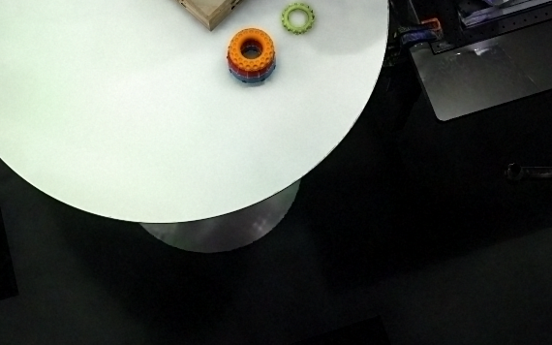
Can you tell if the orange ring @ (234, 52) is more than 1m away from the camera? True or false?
true

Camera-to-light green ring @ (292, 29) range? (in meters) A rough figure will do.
Looking through the camera, the light green ring @ (292, 29) is about 1.8m away.

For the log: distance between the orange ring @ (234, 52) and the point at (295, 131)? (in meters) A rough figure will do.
distance from the orange ring @ (234, 52) to the point at (295, 131) is roughly 0.2m

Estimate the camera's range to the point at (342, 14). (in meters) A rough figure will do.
The scene depth at the point at (342, 14) is 1.8m.

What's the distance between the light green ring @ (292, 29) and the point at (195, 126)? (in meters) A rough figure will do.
The segment joining the light green ring @ (292, 29) and the point at (195, 126) has a length of 0.3m.

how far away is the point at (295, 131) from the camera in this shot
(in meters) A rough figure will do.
Along the camera's viewing axis, the point at (295, 131) is 1.7m out.

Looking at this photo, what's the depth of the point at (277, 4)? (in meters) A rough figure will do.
The estimated depth of the point at (277, 4) from the camera is 1.8m.

